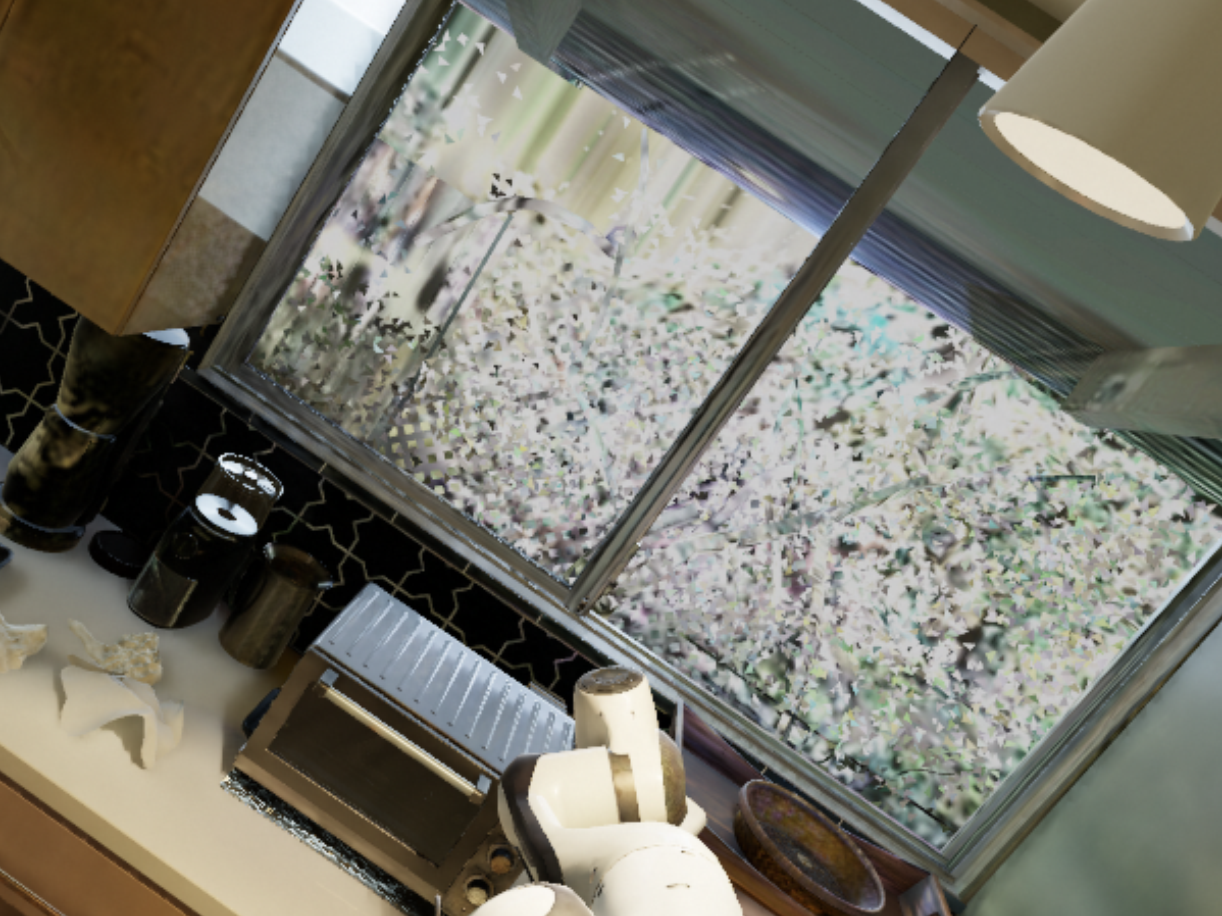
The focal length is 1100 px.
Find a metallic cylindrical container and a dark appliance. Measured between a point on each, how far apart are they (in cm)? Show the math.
Metallic cylindrical container: at (260, 631), depth ≈ 185.0 cm
Dark appliance: at (49, 490), depth ≈ 177.3 cm
Difference across the image ≈ 40.0 cm
Depth difference = 185.0 − 177.3 = 7.7 cm
Straight-line distance = √(difference across the image² + depth difference²) = √(40.0² + 7.7²) = 40.7 cm
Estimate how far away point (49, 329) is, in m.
1.978
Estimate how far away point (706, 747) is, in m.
1.801
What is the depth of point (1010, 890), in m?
1.780
